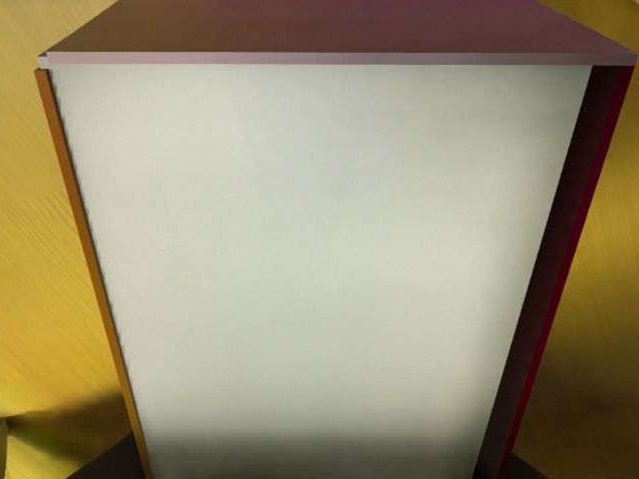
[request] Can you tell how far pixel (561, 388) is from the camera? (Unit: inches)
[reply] 18.4 in.
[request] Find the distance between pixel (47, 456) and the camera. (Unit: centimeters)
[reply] 52.0 cm.
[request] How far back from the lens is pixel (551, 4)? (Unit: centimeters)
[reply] 29.9 cm.
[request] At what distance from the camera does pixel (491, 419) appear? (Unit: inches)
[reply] 2.6 in.
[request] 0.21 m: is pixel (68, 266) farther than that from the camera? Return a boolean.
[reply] True
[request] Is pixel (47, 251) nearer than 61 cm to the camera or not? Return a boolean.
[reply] True
